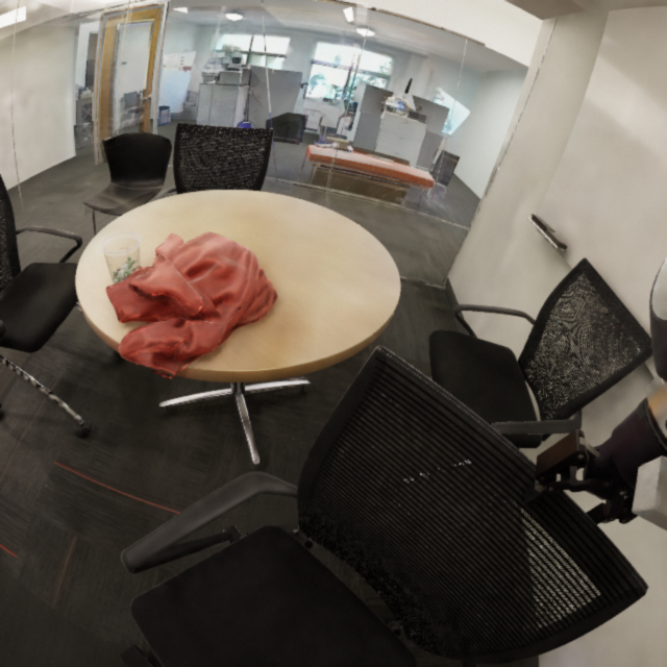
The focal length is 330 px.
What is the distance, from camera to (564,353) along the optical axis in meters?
0.94

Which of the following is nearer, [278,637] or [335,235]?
[278,637]

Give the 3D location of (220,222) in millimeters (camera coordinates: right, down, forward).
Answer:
(-353, -347, 964)

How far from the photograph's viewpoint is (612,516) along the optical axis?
0.23 meters

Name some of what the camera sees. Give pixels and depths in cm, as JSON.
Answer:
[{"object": "red cloth", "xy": [179, 303], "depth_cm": 54.5}, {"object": "black chair", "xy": [465, 378], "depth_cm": 106.0}]

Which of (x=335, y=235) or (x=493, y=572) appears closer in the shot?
(x=493, y=572)

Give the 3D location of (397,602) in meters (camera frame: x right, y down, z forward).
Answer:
(0.111, 0.469, 0.441)

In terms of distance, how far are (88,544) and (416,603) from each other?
107.0 centimetres

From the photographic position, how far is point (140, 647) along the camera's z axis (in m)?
0.56

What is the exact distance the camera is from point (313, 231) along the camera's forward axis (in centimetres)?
103.0

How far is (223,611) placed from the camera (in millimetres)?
441

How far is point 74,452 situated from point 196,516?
3.155ft

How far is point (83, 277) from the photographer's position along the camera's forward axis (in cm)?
64.7

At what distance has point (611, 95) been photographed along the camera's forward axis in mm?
742

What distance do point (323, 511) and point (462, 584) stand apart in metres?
0.24

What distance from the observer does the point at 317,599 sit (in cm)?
50.0

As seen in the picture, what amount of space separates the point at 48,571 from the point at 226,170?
5.912 feet

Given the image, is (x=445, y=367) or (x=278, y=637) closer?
(x=278, y=637)
